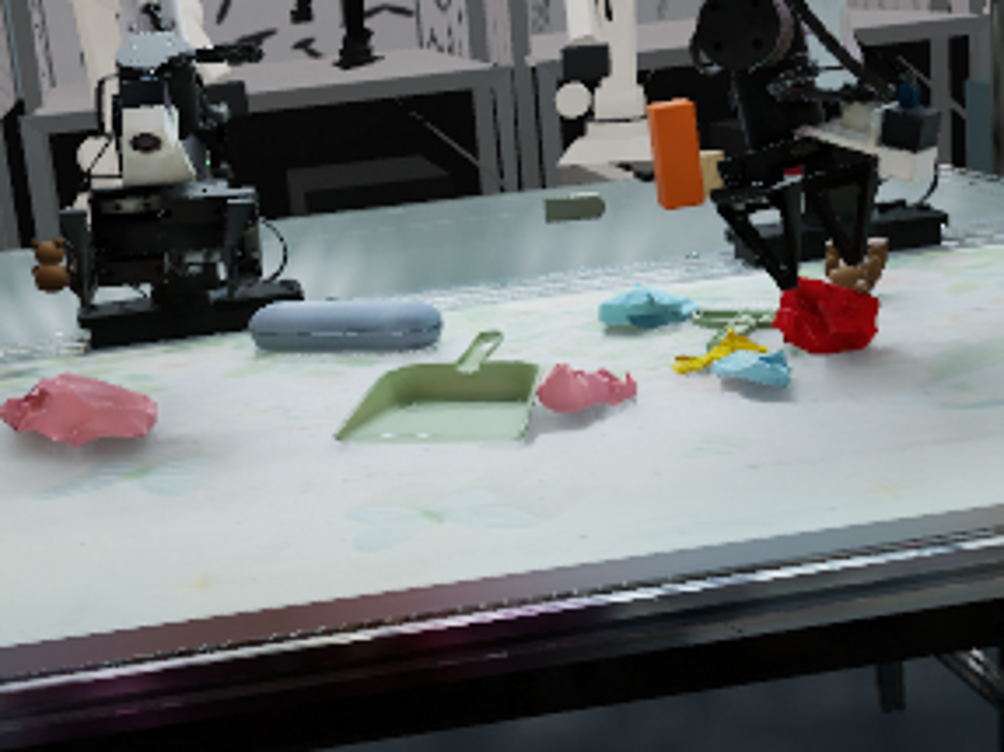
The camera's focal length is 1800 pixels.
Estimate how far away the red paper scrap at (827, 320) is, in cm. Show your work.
Physical size ≈ 7.6 cm
Edge pixels: (776, 308), (877, 333)
Size in the image = sqrt((877 - 776)^2 + (333 - 308)^2) = 104 px
Distance from the camera = focal length * physical size / size in the image = 1800 * 7.6 / 104 = 131.5 cm
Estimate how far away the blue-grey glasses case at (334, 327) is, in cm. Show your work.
Physical size ≈ 16.5 cm
Edge pixels: (249, 327), (444, 327)
Size in the image = 444 - 249 = 195 px
Distance from the camera = focal length * physical size / size in the image = 1800 * 16.5 / 195 = 152.3 cm
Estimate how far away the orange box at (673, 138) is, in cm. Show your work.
Physical size ≈ 11.4 cm
Edge pixels: (669, 102), (682, 205)
Size in the image = sqrt((682 - 669)^2 + (205 - 102)^2) = 104 px
Distance from the camera = focal length * physical size / size in the image = 1800 * 11.4 / 104 = 197.3 cm
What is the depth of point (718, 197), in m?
1.277
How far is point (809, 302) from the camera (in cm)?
132.0
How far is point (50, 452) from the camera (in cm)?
124.2
